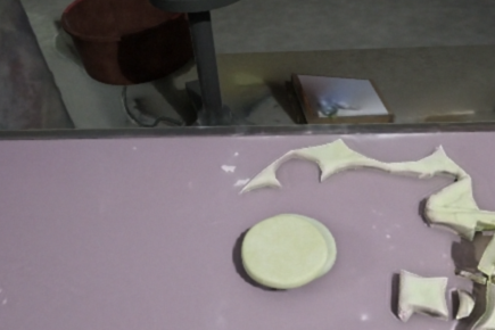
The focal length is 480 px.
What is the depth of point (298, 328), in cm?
37.3
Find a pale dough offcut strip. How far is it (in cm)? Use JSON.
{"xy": [454, 206], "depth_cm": 43.5}
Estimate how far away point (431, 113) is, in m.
1.676
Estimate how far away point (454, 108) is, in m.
1.681
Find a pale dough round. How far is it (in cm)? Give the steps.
Pixel: (293, 247)
Opposite edges: (241, 252), (327, 252)
Span in pixels = 327 - 241 = 86 px
Physical span: about 7.3 cm
Depth = focal length * physical span / span in pixels = 480 * 7.3 / 86 = 40.7 cm
